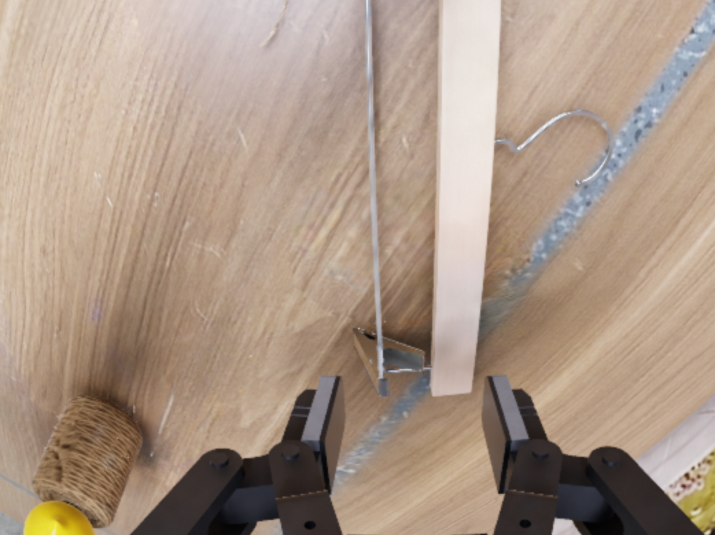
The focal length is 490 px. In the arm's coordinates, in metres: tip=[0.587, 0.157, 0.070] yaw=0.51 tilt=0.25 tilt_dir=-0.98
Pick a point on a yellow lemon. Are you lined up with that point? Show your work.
Yellow lemon: pixel (69, 531)
Spot straight below the gripper: (406, 216)
Gap right in the picture: about -0.243 m
Gap up in the picture: about -0.182 m
Picture right, in the arm's axes = (cos(yaw), sin(yaw)) = (cos(0.51), sin(0.51)) = (0.873, 0.488)
Picture up, in the arm's axes = (-sin(yaw), cos(yaw)) = (-0.488, 0.873)
Move = gap right * picture right + gap up * picture up = -0.243 * (0.873, 0.488) + (-0.182) * (-0.488, 0.873) = (-0.123, -0.277) m
New position = tip + move = (0.587, 0.157) + (-0.123, -0.277) = (0.464, -0.120) m
Length of the move = sqrt((-0.123)^2 + (-0.277)^2) = 0.303 m
Lined up (within 0.02 m)? 0.303 >= 0.02, so no
